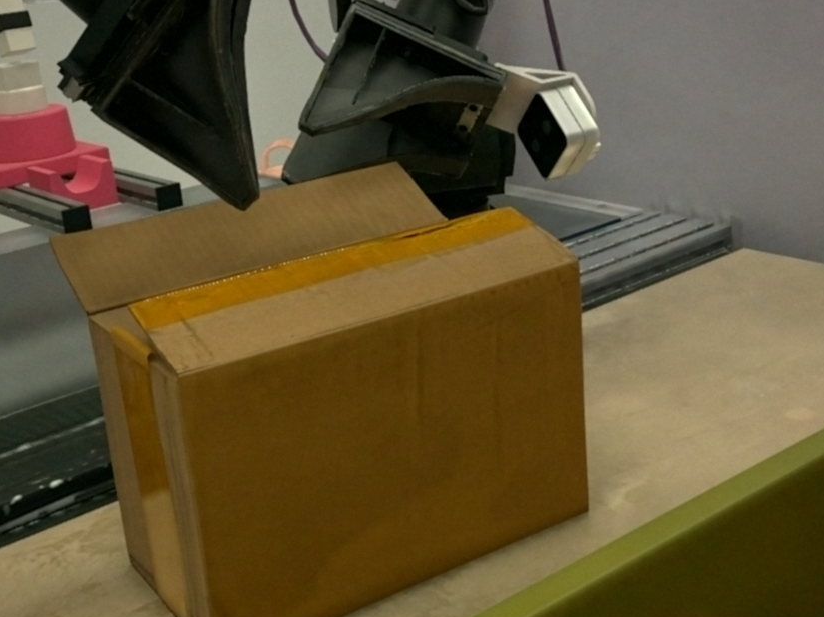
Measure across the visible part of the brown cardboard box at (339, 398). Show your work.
Real size ≈ 23.1 cm
Endpoints: (111, 456), (582, 337)
Size in pixels = √((582 - 111)² + (456 - 337)²) = 486 px
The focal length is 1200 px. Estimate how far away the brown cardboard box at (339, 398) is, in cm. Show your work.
Depth = focal length · real size / size in pixels = 1200 · 23.1 / 486 = 57.0 cm
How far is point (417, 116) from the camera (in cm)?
74.6
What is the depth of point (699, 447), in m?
0.671
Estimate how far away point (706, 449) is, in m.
0.668
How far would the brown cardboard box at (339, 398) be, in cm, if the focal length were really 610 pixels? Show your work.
Depth = focal length · real size / size in pixels = 610 · 23.1 / 486 = 29.0 cm
